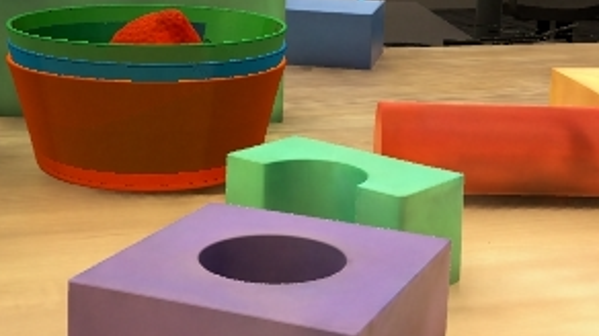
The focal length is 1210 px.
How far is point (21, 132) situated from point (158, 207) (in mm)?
144

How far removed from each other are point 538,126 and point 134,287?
0.251m

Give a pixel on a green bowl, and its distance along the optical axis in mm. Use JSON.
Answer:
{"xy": [236, 37], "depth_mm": 571}

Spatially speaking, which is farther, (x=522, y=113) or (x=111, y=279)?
(x=522, y=113)

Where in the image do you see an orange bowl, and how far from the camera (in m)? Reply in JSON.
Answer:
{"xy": [220, 115], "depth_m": 0.493}

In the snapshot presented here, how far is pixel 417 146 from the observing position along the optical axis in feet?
1.622

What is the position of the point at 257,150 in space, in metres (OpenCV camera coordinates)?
(-0.015, -0.006, 0.426)

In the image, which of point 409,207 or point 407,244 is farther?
point 409,207

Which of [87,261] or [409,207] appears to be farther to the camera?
[87,261]

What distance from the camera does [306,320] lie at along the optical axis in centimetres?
27.6

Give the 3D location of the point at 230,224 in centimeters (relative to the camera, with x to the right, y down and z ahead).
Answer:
(-1.9, 1.6, 34.3)

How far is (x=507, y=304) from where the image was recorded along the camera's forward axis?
1.289 feet

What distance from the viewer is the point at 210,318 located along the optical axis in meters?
0.283

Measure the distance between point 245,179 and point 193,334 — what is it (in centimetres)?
13.6

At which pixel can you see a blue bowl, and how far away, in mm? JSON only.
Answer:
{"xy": [144, 74], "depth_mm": 475}

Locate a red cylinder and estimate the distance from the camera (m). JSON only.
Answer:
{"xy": [509, 136], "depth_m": 0.496}

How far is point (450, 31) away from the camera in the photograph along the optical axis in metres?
1.686

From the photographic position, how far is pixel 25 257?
1.398 ft

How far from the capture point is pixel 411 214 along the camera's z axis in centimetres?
38.0

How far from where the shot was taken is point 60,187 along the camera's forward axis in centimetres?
51.0

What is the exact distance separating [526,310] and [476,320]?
0.020 meters
